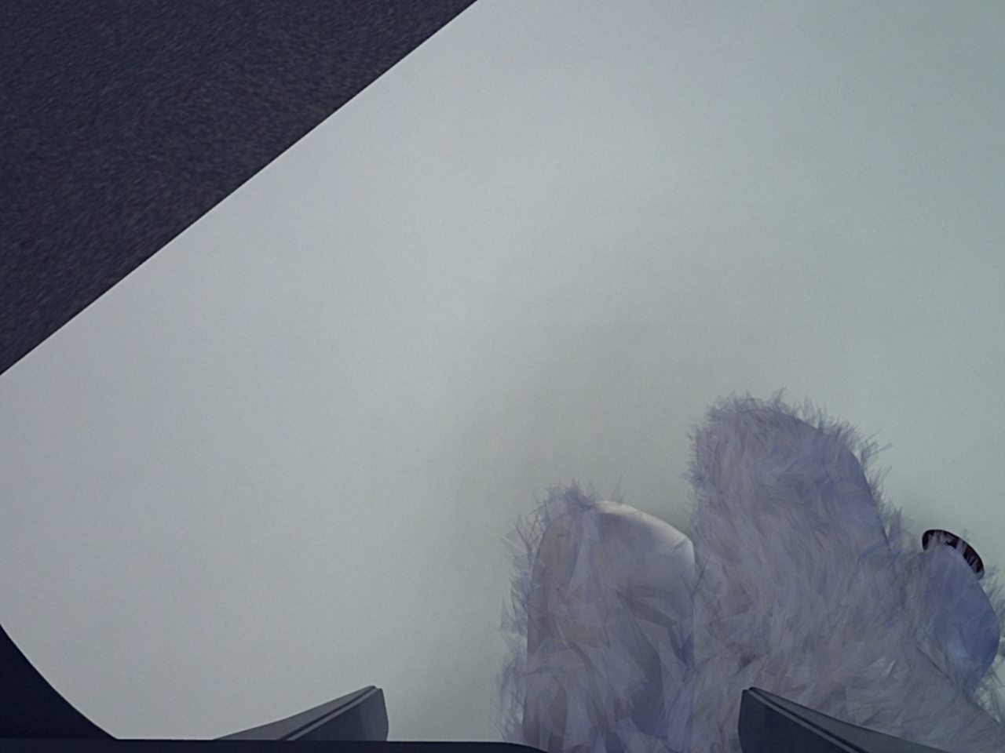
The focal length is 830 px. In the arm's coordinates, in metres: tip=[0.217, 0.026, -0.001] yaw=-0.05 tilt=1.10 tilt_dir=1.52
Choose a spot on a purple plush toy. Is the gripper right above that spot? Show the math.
Purple plush toy: pixel (793, 572)
Where the gripper would land: (560, 716)
Offset right in the image ≈ 0.061 m
Offset up in the image ≈ 0.043 m
Image right, in the arm's axes = (cos(yaw), sin(yaw)) = (cos(-0.05), sin(-0.05)) = (0.999, -0.050)
Image up, in the arm's axes = (-sin(yaw), cos(yaw)) = (0.050, 0.999)
Move = offset right × image right + offset up × image up = 0.061 × (0.999, -0.050) + 0.043 × (0.050, 0.999) = (0.063, 0.040) m
Target = tip + move = (0.217, 0.026) + (0.063, 0.040) = (0.280, 0.066) m
Length of the move = √(0.063² + 0.040²) = 0.075 m
Lined up (within 0.02 m)? 0.075 ≥ 0.02, so no
